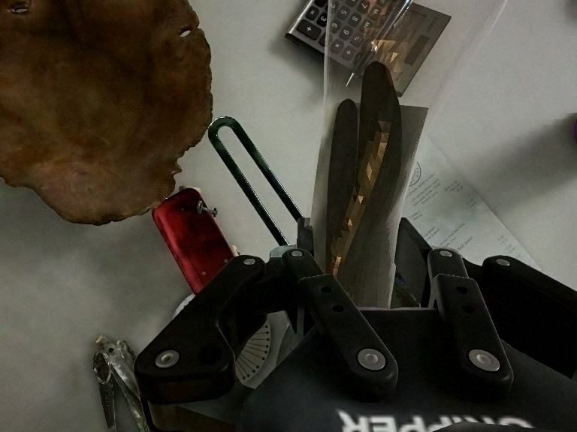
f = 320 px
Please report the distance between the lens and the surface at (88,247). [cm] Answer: 33.2 cm, roughly.
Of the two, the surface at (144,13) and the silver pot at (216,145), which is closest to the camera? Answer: The silver pot at (216,145) is closer.
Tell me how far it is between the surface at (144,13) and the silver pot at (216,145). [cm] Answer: Straight line: 19.2 cm.
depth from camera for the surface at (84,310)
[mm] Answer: About 327 mm.
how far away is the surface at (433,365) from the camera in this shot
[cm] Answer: I'd say 7.8 cm.
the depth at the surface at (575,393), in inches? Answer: About 2.8 in from the camera.
